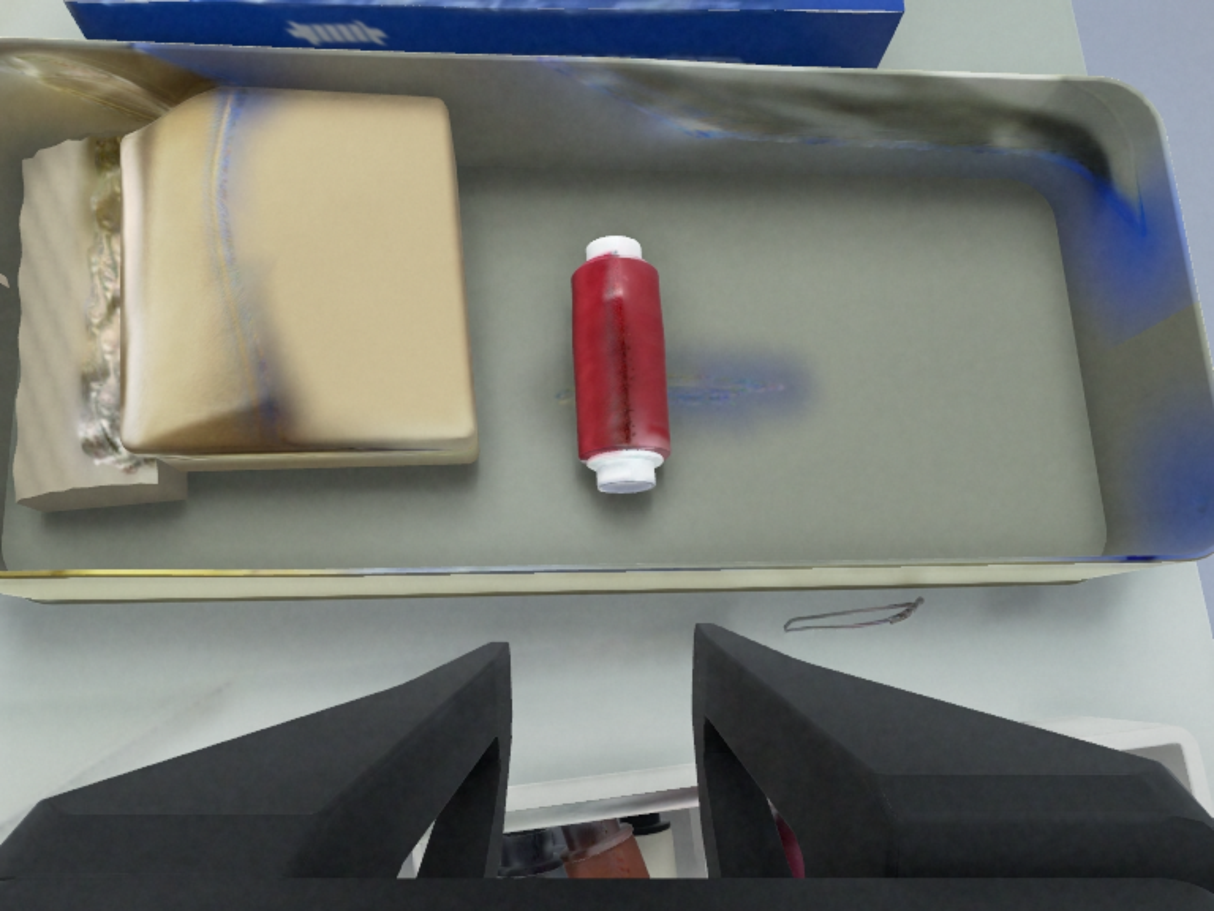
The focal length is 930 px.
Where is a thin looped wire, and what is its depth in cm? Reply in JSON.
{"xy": [912, 608], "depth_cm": 21.9}
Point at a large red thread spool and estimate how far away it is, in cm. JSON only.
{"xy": [629, 306], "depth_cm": 20.9}
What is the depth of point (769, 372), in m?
0.23
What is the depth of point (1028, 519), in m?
0.23
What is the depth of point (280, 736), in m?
0.07
